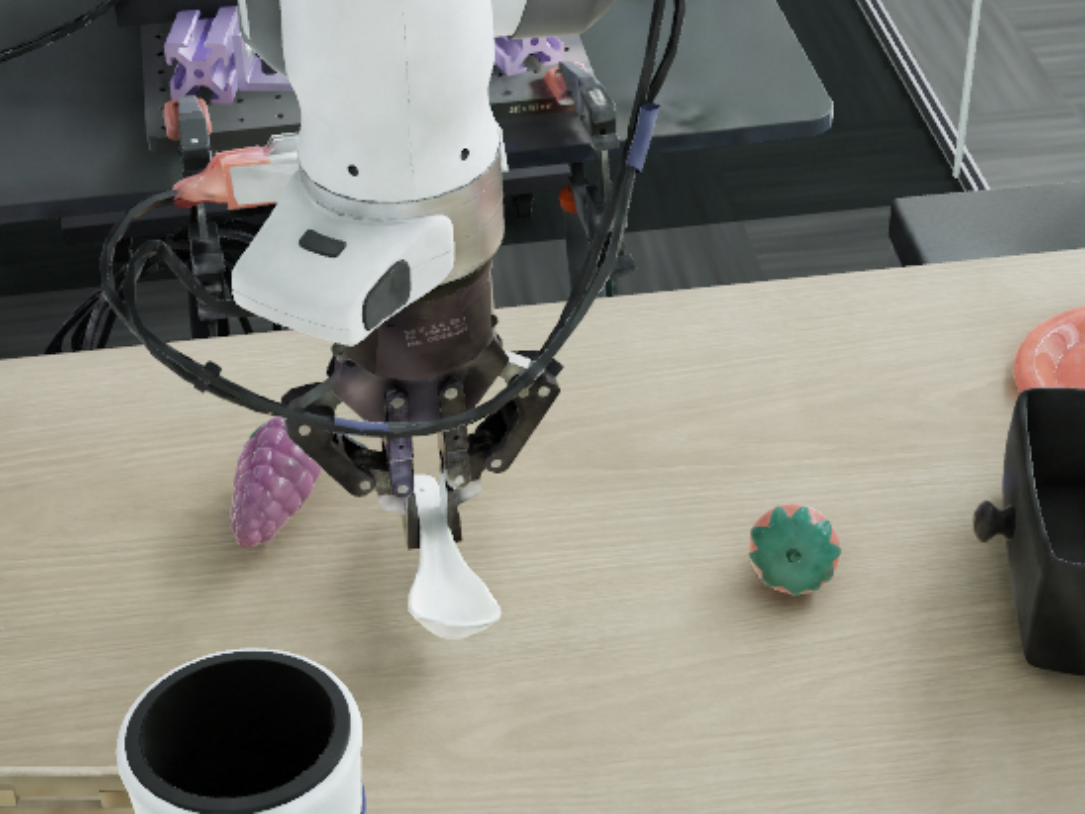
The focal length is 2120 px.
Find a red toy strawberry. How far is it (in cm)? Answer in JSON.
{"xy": [808, 559], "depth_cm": 104.1}
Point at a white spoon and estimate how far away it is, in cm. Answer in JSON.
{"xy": [456, 609], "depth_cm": 102.5}
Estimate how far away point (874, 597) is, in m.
1.06
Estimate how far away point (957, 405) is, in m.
1.18
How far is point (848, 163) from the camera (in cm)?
277.9
